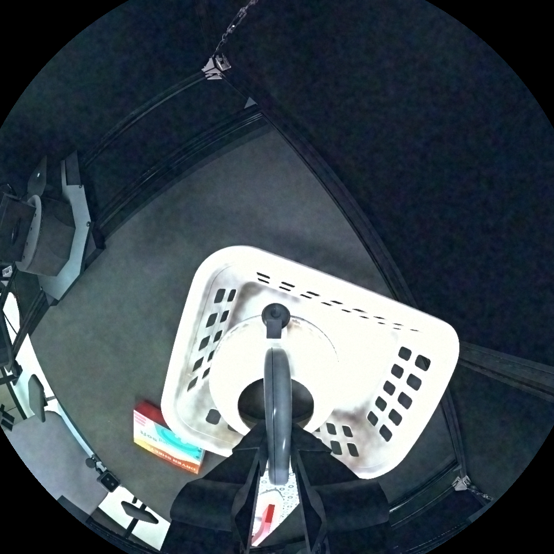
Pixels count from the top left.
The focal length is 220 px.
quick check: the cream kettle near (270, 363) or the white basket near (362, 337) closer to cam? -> the cream kettle
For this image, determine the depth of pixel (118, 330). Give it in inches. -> 10.6 in
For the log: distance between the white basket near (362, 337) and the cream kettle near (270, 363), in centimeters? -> 20.2 cm
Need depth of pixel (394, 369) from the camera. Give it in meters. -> 0.271 m
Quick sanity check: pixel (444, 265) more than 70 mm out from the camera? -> yes
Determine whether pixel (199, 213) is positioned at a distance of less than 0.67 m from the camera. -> yes
